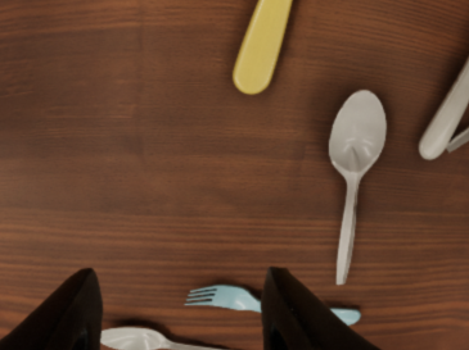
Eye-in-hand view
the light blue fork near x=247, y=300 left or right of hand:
right
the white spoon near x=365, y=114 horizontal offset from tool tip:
10.7 centimeters to the right
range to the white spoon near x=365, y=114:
22.0 centimeters
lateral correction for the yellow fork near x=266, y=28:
4.3 centimeters to the right
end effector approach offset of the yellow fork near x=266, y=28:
14.0 centimeters
